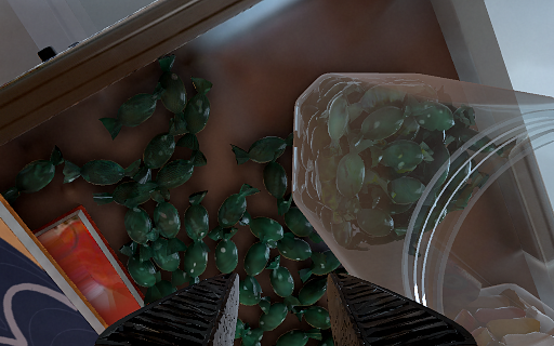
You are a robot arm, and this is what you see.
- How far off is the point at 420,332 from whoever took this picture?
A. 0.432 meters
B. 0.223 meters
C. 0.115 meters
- C
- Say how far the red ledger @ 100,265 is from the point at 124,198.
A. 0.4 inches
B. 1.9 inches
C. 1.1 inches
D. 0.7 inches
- B
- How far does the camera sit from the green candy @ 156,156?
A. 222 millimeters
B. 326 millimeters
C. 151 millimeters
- B
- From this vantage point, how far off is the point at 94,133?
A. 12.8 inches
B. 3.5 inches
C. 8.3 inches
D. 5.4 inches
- A
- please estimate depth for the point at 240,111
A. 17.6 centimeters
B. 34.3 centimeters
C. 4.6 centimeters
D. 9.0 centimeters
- B
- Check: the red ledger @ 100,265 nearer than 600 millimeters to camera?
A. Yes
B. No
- A
